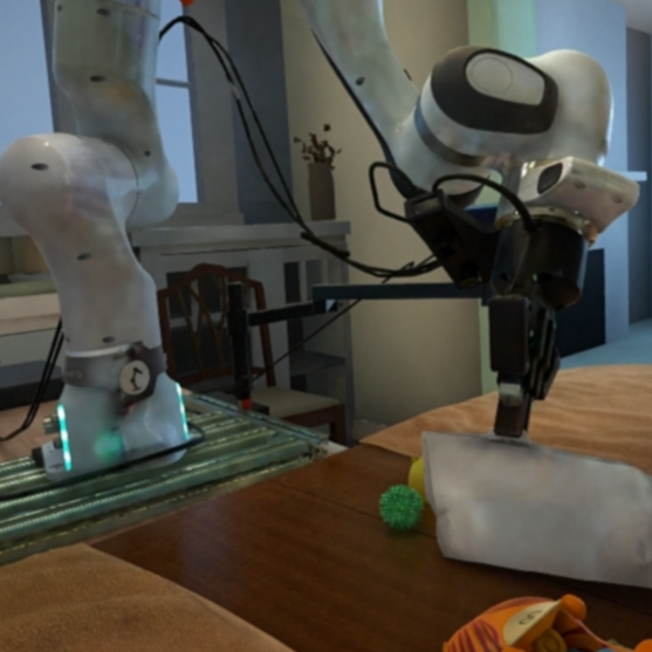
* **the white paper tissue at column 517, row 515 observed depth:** 51 cm
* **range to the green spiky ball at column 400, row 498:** 60 cm
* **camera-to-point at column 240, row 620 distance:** 48 cm
